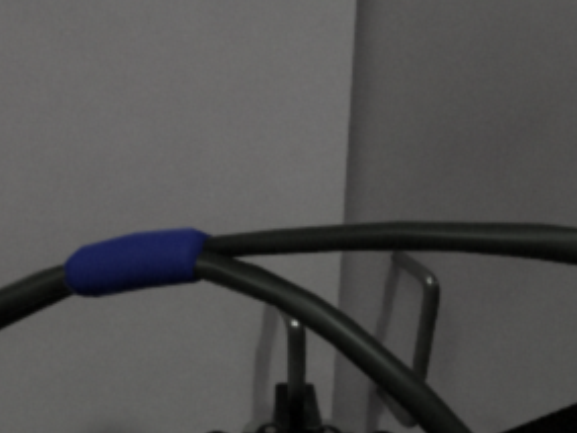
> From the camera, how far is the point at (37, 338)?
15 cm
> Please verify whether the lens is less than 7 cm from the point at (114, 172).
no
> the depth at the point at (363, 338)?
7 cm
